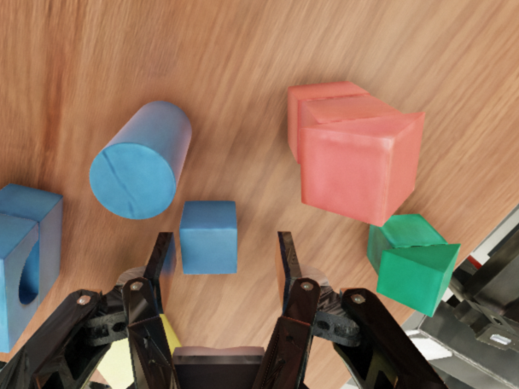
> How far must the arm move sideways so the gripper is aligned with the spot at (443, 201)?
Right: 126 mm
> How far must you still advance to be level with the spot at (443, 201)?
About 22 mm
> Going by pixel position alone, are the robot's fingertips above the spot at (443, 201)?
No
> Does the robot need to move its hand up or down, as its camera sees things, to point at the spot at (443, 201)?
Up
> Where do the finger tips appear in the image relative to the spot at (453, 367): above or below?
Above
